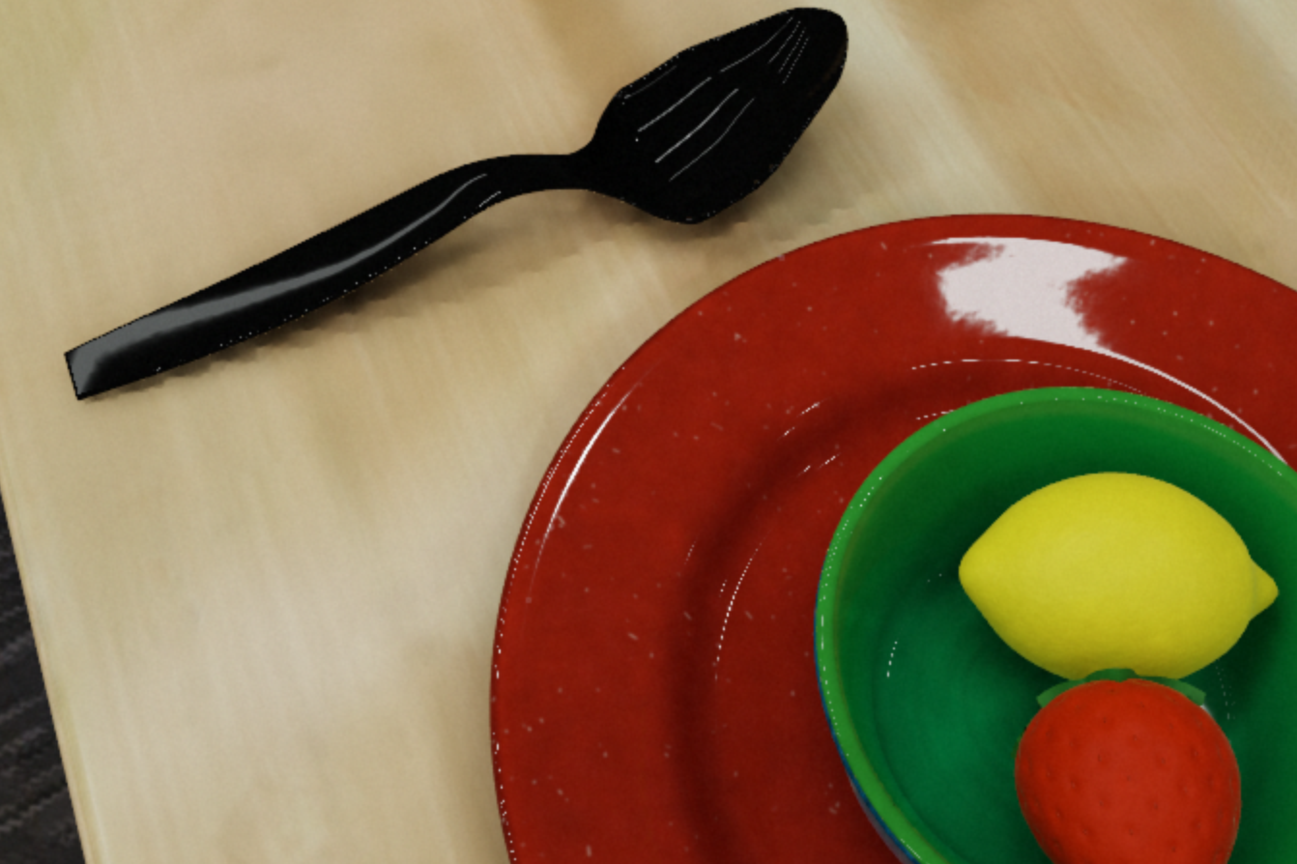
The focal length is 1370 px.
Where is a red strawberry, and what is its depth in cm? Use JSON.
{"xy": [1164, 799], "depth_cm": 25.3}
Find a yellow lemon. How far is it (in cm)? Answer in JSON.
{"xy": [1083, 584], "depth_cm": 27.6}
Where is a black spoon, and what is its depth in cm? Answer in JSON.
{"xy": [644, 161], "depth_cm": 39.8}
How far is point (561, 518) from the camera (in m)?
0.319
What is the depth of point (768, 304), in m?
0.350
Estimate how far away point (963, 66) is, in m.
0.422
